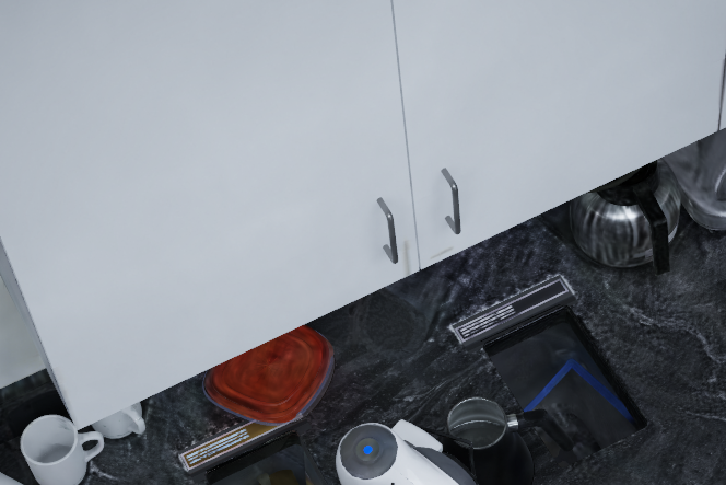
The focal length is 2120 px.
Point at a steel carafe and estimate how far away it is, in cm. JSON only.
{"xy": [643, 231], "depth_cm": 305.0}
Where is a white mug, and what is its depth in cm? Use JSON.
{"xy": [56, 469], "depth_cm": 292.1}
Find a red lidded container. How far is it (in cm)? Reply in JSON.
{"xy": [317, 400], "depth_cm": 299.5}
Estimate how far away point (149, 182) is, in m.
2.215
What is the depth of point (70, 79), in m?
2.037
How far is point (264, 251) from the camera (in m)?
2.411
